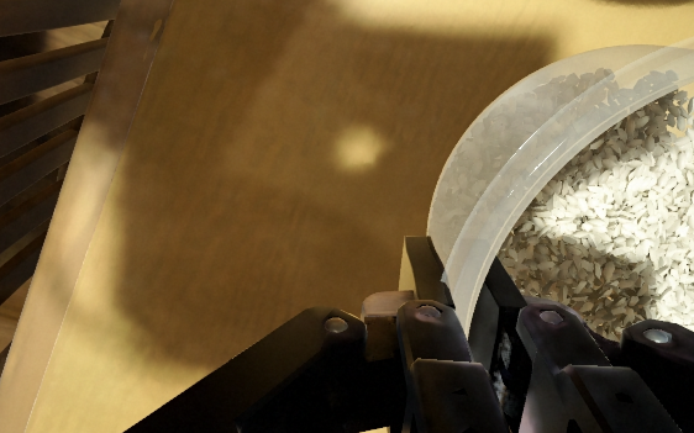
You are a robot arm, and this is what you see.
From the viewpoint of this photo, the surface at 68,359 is 16.0 inches away.
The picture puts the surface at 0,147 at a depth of 15.9 inches.
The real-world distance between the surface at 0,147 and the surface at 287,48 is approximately 7.7 inches.
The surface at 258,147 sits 14.5 inches from the camera.
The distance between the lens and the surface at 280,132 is 14.4 inches.
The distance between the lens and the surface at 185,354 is 16.3 inches.
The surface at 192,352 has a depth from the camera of 16.3 inches.
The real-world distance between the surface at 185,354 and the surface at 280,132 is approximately 6.1 inches.
